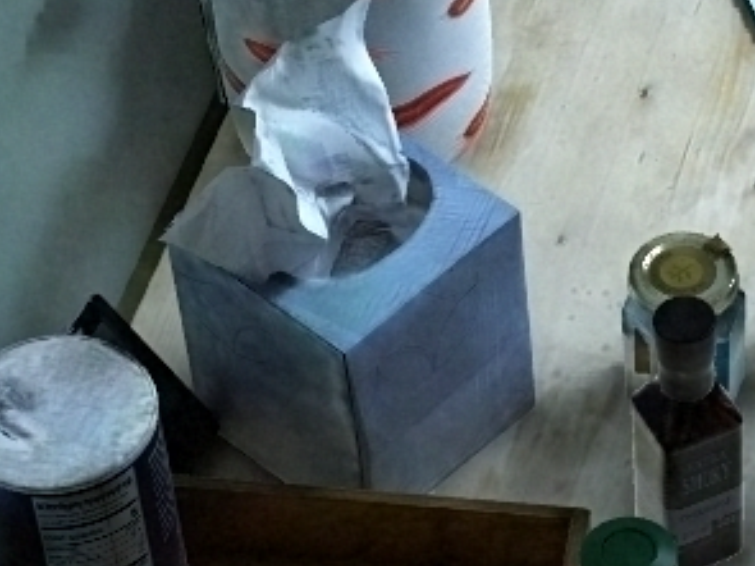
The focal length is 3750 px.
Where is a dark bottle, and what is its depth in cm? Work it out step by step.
Position in the image: (702, 444)
Endpoints: (634, 469), (741, 469)
Size in the image = 741 - 634 = 107 px
Actual size ≈ 4.9 cm
Depth = focal length * actual size / size in the image = 3750 * 4.9 / 107 = 171.7 cm
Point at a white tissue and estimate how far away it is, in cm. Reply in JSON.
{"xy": [272, 201], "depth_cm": 157.9}
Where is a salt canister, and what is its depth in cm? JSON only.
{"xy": [103, 516], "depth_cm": 155.7}
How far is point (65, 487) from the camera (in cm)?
153.7
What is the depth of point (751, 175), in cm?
184.0
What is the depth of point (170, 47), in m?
1.814
